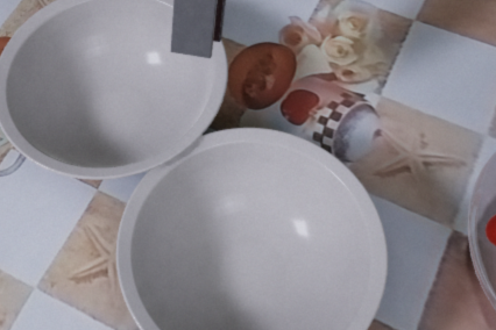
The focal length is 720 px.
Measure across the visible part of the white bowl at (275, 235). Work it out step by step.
Physical size ≈ 13.5 cm
Edges: (116, 248), (387, 248)
Size in the image = 387 − 116 = 271 px
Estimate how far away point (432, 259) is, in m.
0.40
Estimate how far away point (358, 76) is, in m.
0.47
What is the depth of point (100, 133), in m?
0.45
